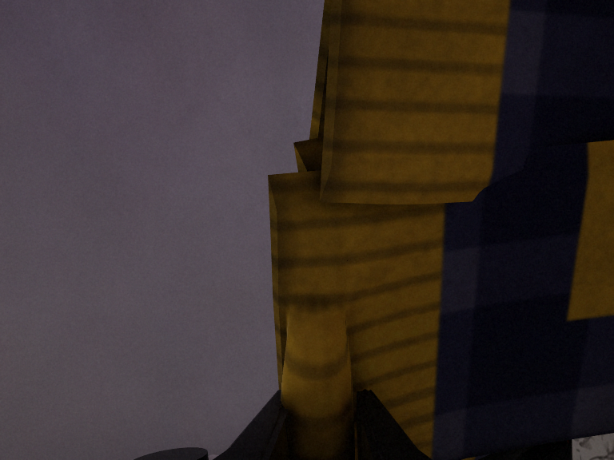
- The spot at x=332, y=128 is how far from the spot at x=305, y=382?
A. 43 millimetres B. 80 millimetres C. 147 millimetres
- A
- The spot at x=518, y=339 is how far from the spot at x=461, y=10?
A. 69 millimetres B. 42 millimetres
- A
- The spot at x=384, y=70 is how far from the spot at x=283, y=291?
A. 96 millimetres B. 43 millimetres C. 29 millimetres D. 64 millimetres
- B
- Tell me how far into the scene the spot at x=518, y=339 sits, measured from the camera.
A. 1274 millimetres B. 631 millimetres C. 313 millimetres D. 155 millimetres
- D
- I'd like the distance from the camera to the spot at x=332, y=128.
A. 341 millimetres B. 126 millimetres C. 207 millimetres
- B
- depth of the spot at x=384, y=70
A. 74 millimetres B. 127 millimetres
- B
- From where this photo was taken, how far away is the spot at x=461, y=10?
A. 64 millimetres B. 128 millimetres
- B
